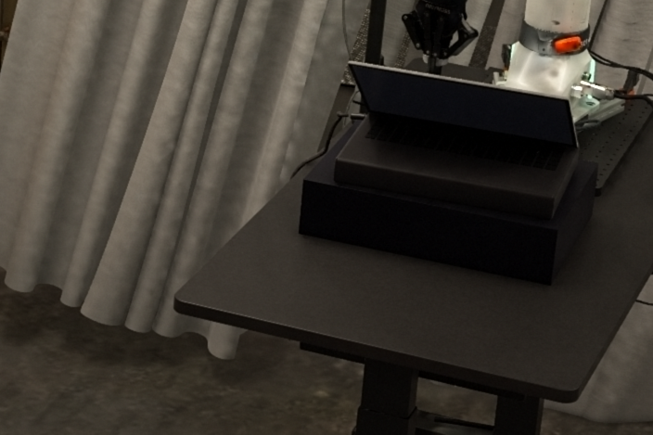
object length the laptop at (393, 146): 0.35 m
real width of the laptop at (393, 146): 0.19 m
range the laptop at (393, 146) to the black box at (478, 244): 0.22 m
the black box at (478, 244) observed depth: 3.85 m
